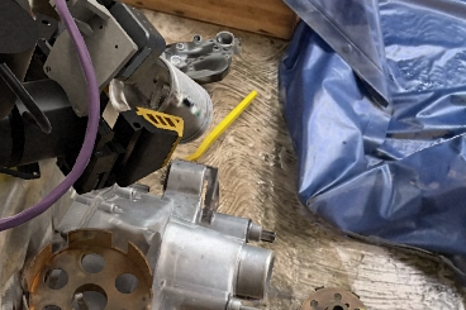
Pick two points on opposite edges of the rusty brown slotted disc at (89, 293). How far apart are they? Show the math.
Real size ≈ 10.5 cm
Endpoints: (25, 293), (152, 293)
Size in the image = 152 − 25 = 127 px
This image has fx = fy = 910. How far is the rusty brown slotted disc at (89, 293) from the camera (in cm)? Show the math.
Depth = focal length × real size / size in the image = 910 × 10.5 / 127 = 75.2 cm
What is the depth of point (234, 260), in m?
0.92
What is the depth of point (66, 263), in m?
0.77
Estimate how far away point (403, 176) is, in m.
1.24
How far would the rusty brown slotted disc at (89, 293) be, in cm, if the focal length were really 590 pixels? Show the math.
Depth = focal length × real size / size in the image = 590 × 10.5 / 127 = 48.8 cm
